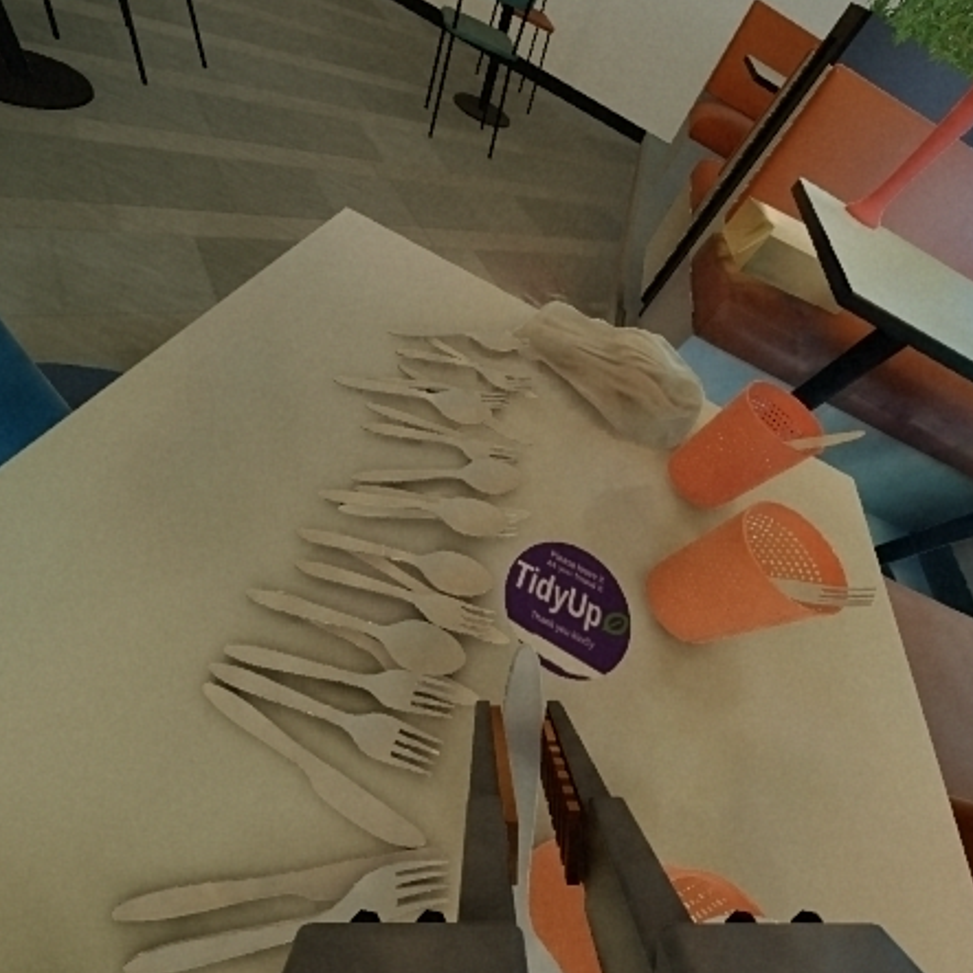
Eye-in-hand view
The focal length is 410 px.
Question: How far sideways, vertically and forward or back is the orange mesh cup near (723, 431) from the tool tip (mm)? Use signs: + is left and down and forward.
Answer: [-237, -111, 298]

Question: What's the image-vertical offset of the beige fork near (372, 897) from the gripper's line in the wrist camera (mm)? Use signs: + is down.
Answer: 152

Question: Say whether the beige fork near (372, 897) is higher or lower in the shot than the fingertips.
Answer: lower

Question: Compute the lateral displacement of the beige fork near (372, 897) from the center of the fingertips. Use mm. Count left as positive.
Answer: 64

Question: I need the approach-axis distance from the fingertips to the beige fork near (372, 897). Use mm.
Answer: 83

